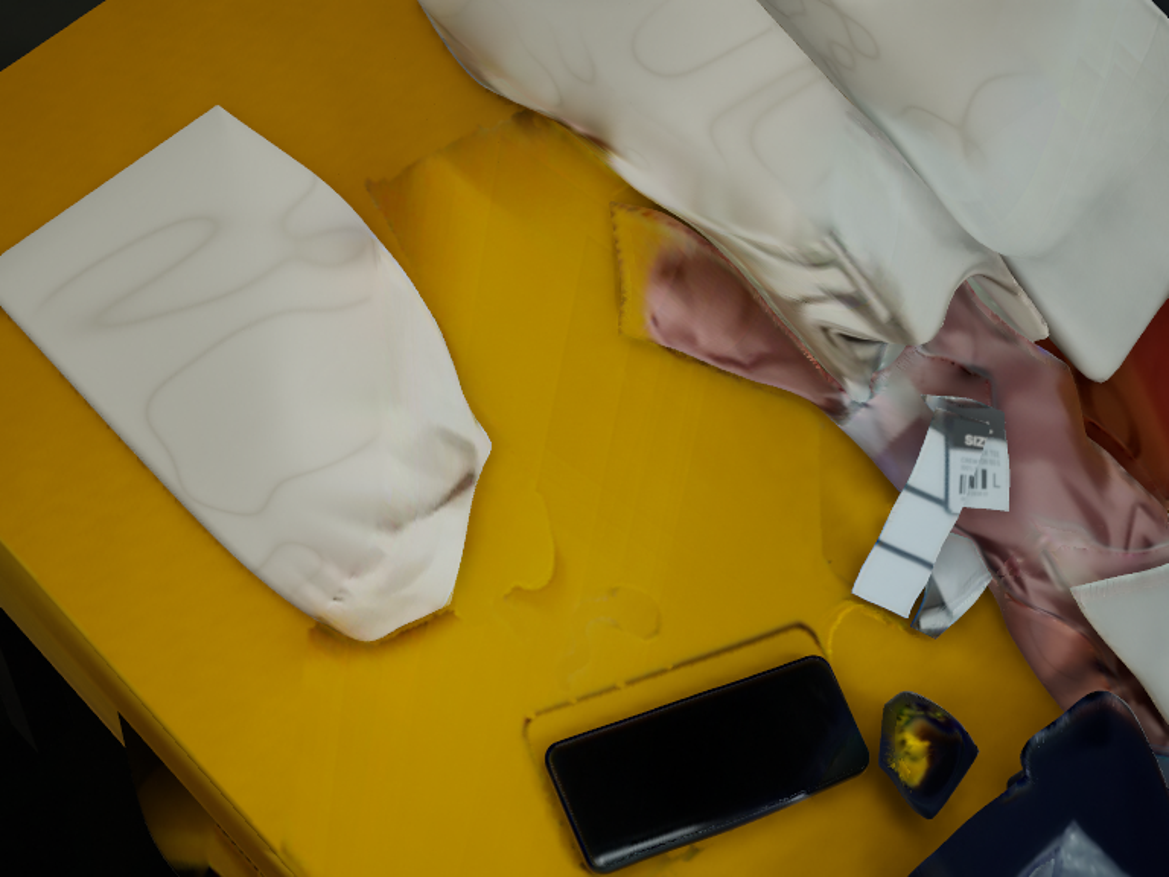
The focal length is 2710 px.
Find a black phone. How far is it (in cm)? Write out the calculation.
Position in the image: (646, 772)
Opposite edges: (564, 814), (850, 712)
Span in pixels = sqrt((850 - 564)^2 + (814 - 712)^2) = 304 px
Real span ≈ 17.7 cm
Depth = focal length * real span / span in pixels = 2710 * 17.7 / 304 = 157.8 cm
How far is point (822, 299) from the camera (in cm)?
163.1
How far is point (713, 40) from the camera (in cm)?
168.8
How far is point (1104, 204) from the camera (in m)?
1.61
